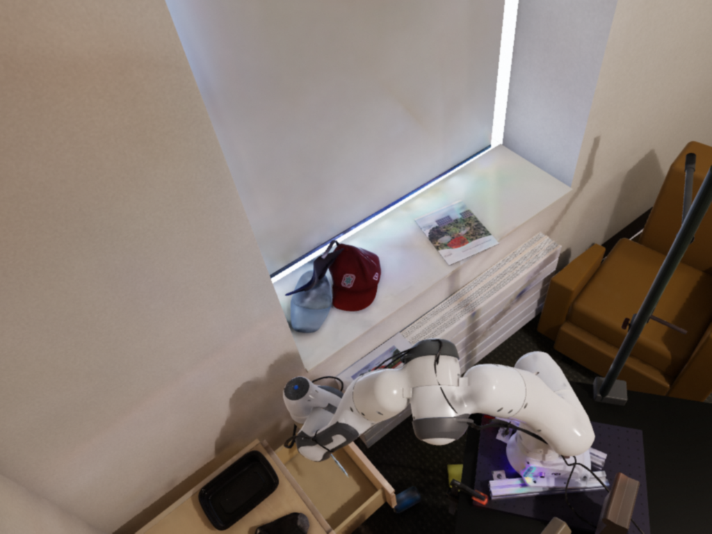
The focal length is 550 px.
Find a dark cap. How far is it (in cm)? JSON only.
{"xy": [329, 258], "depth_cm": 200.4}
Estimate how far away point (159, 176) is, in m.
1.087
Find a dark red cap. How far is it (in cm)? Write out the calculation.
Pixel: (354, 295)
Endpoints: (344, 310), (360, 247)
Size in the image = √((360 - 344)² + (310 - 247)²) = 65 px
Real size ≈ 24.6 cm
Depth = focal length × real size / size in the image = 550 × 24.6 / 65 = 208.2 cm
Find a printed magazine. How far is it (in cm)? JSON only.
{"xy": [454, 230], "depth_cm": 215.9}
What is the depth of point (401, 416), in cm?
229.3
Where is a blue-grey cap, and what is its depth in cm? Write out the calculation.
Pixel: (312, 312)
Endpoints: (290, 304), (331, 304)
Size in the image = 331 - 290 = 41 px
Real size ≈ 14.9 cm
Depth = focal length × real size / size in the image = 550 × 14.9 / 41 = 199.9 cm
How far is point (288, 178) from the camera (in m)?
1.831
